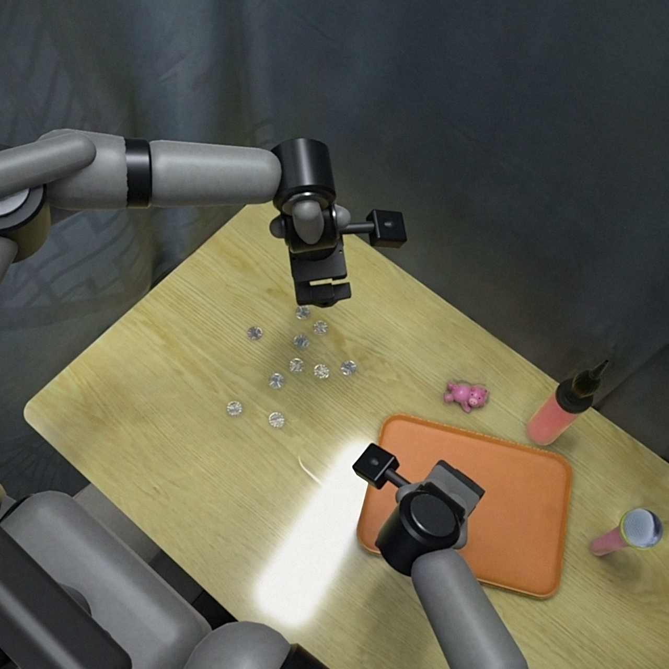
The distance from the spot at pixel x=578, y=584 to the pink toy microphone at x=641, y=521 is 18.7 cm.
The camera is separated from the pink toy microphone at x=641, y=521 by 92.0 cm.
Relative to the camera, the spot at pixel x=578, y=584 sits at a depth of 105.5 cm.
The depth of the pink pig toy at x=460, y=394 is 114.9 cm.
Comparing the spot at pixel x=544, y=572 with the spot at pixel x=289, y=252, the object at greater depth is the spot at pixel x=544, y=572.
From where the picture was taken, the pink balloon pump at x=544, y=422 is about 107.5 cm away.
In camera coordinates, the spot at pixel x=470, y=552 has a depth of 106.6 cm.
